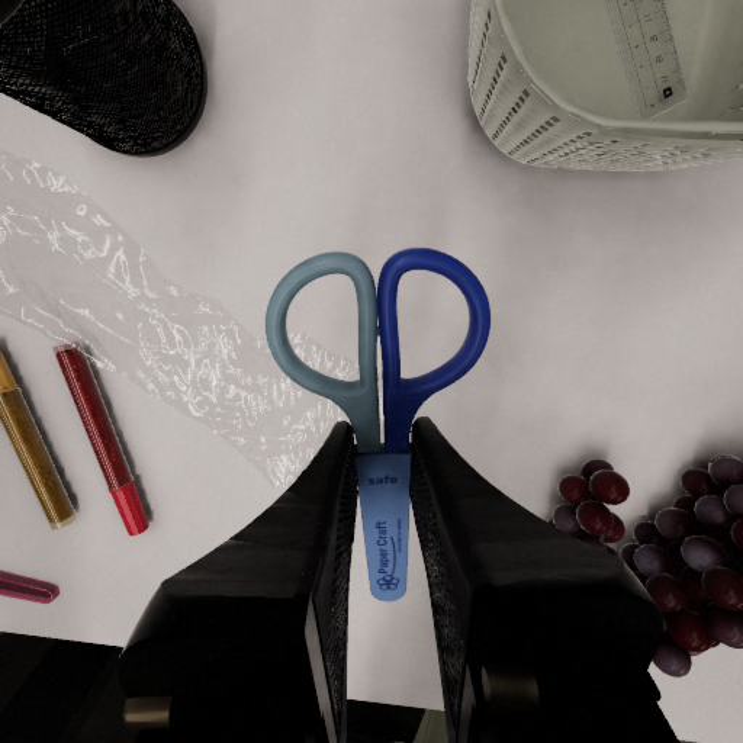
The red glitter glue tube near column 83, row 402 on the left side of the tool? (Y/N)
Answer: Y
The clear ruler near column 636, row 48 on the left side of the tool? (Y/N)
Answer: N
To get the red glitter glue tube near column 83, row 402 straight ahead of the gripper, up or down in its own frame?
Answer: To aim directly at the red glitter glue tube near column 83, row 402, the end effector must shift, in its own frame, down.
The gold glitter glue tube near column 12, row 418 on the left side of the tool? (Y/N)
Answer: Y
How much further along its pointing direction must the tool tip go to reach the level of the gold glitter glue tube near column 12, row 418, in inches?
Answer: 4.1 in from the fingertips.
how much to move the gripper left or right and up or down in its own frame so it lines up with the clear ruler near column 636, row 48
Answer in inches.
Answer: Shift 5.3 in right and 5.5 in up.
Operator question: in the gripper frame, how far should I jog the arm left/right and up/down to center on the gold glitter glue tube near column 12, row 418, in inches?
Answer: It's 8.9 in left and 2.2 in down in the gripper's frame.
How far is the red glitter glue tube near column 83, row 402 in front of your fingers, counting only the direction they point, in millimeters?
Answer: Looks like 105 mm.
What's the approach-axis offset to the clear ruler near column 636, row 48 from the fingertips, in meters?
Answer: Roughly 0.148 m ahead of the tips.
